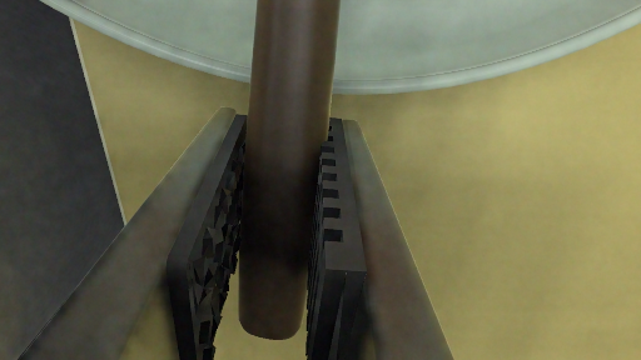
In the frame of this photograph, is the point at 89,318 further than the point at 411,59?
No

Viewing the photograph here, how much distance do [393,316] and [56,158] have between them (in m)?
0.159

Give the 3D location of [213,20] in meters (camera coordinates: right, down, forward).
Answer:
(-0.023, -0.034, 0.076)

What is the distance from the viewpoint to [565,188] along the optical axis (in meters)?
0.116

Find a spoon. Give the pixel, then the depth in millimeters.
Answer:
[299,123], 55 millimeters

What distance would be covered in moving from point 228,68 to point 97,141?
0.136 metres

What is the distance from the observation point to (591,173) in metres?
0.114

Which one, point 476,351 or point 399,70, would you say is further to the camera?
point 476,351

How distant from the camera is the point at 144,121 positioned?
104 mm

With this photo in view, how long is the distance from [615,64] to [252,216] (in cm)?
10.6

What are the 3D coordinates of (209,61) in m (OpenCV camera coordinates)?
(-0.020, -0.021, 0.065)

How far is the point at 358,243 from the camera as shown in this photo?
3.8cm

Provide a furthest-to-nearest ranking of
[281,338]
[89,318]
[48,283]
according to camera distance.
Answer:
[48,283], [281,338], [89,318]

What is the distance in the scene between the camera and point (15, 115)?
131mm

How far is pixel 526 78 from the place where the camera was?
0.328 ft

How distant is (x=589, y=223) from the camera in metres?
0.122

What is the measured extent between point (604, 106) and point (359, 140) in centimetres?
8.8

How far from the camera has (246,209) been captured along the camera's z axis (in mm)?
62
